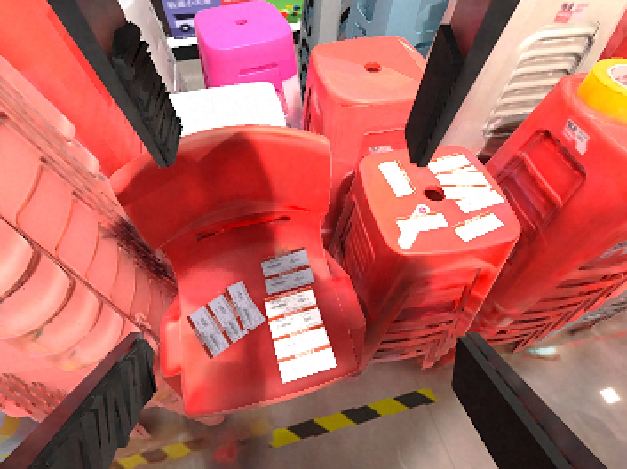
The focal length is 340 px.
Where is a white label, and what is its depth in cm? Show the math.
Pixel: (288, 276)
Edges: (266, 285), (312, 273)
Size in the image = sqrt((312 - 266)^2 + (285 - 273)^2) = 48 px
Actual size ≈ 9.3 cm
Depth = focal length * actual size / size in the image = 340 * 9.3 / 48 = 65.9 cm
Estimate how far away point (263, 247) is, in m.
0.704
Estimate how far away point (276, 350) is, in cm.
58.7
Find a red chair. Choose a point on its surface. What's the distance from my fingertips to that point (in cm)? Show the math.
Where the fingertips would meet: pixel (303, 362), depth ≈ 10.9 cm
Red chair: pixel (263, 171), depth ≈ 56.6 cm
Forward = object depth - fingertip depth = 56.6 - 10.9 = 45.7 cm
Right of the fingertips ≈ -7.1 cm
Down from the fingertips ≈ -12.4 cm
Total distance = sqrt(forward^2 + right^2 + down^2) = sqrt(45.7^2 + (-7.1)^2 + (-12.4)^2) = 47.9 cm
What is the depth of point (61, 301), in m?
0.424
